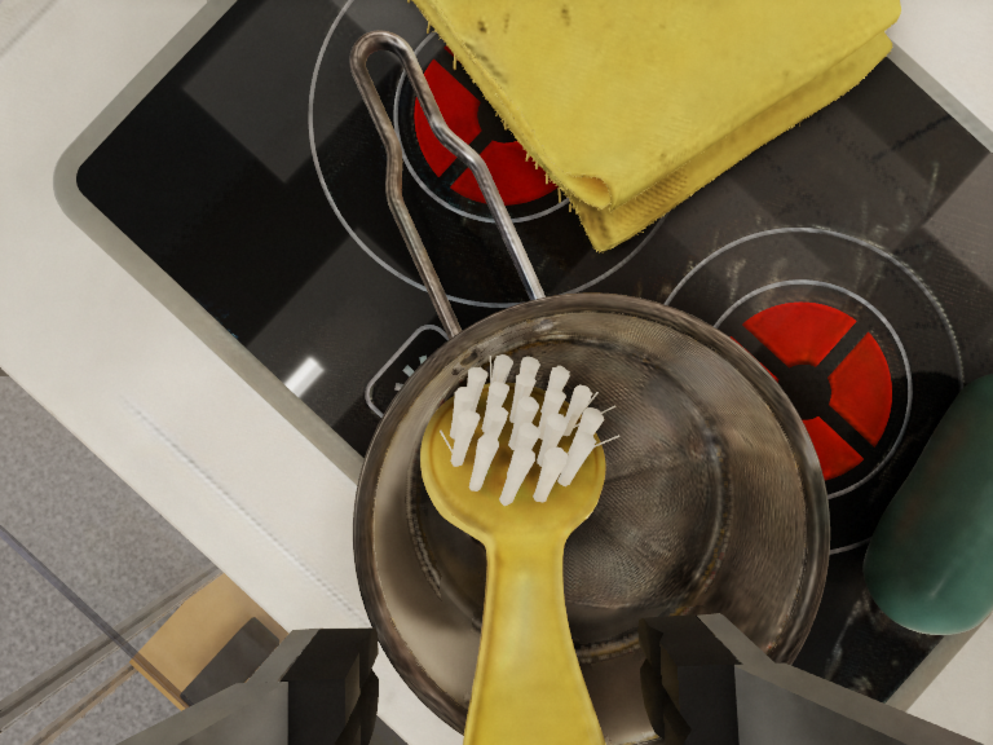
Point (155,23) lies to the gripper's left.
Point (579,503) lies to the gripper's right.
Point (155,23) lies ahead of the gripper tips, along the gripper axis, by 0.03 m.
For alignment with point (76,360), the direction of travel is left.
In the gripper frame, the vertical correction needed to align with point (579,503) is 0.03 m up.
